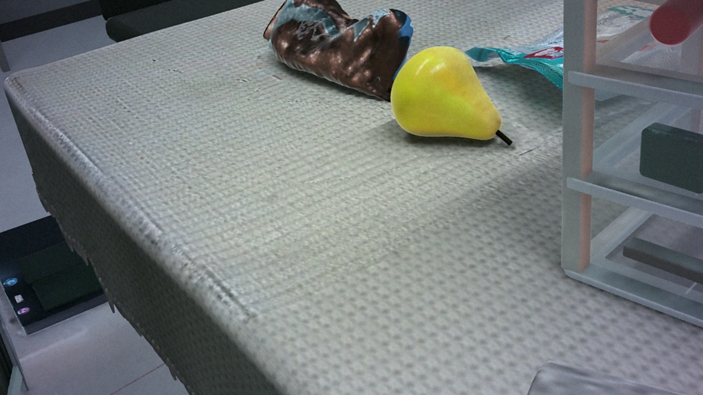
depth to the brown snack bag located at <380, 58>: 74.6 cm.
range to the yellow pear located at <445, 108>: 62.2 cm.
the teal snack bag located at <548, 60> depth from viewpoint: 66.9 cm.
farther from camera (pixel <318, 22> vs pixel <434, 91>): Pixel <318, 22>.
